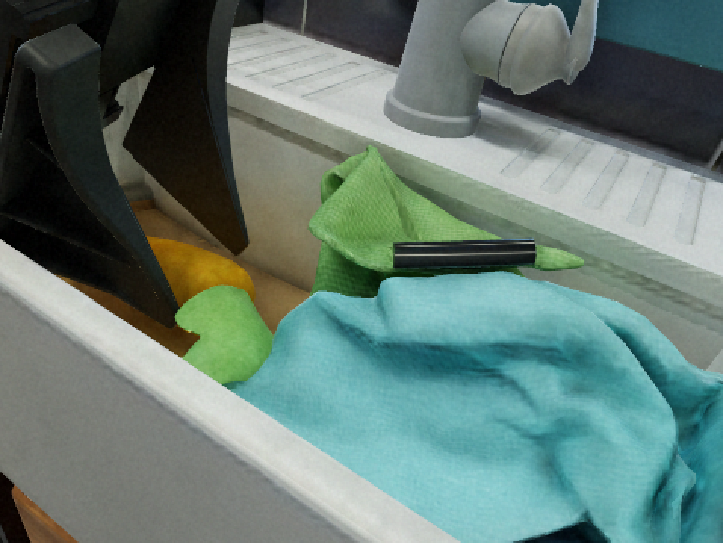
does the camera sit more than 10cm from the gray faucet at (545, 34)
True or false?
true
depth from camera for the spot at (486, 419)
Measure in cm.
18.9cm
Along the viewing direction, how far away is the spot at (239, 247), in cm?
27.3cm
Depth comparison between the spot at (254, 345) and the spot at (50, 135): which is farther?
the spot at (254, 345)
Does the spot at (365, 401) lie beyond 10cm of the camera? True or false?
true
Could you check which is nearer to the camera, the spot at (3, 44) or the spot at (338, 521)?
the spot at (338, 521)
